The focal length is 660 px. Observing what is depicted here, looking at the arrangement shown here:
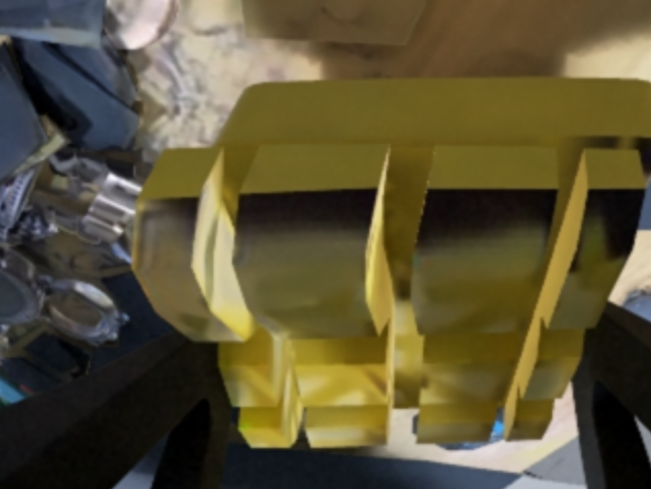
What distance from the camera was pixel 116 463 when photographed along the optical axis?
2.60 inches

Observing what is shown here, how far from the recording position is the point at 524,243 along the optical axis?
0.073m

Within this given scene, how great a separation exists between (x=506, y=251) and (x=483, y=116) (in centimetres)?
1.7

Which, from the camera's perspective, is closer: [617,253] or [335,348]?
[617,253]

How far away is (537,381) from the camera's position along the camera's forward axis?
98 mm

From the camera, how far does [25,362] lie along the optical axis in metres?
0.268

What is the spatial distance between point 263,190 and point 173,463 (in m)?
0.047

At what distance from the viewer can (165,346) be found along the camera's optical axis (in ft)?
0.279

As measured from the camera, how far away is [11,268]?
0.213 meters

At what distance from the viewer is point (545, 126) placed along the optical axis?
7.5 cm

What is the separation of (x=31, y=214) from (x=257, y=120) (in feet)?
0.467

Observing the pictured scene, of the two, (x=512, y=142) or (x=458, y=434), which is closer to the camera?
(x=512, y=142)

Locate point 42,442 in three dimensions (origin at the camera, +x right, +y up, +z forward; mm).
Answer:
(-26, -18, 54)

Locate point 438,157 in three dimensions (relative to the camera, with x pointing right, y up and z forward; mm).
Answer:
(13, 10, 74)

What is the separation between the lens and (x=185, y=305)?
0.258 feet

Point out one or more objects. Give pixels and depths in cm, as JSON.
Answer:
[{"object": "large black sheet", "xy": [265, 479], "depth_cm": 33.7}, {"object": "yellow compartment block", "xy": [502, 239], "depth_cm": 7.2}]

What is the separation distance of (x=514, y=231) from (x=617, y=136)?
1.8 cm
